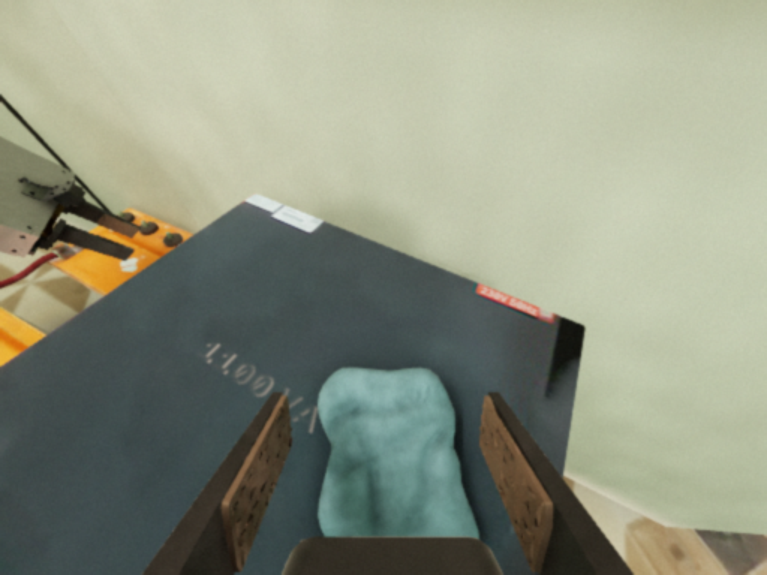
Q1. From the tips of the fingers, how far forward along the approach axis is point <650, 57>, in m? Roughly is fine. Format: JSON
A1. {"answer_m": 0.08}

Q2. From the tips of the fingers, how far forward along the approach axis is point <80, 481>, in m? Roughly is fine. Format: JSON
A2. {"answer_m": 0.02}

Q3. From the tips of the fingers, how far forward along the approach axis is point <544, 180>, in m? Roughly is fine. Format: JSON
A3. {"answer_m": 0.14}

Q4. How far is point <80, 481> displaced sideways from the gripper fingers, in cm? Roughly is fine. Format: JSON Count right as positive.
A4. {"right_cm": -16}

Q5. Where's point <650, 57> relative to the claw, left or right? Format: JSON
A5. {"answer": "right"}

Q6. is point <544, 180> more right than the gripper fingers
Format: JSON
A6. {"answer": true}

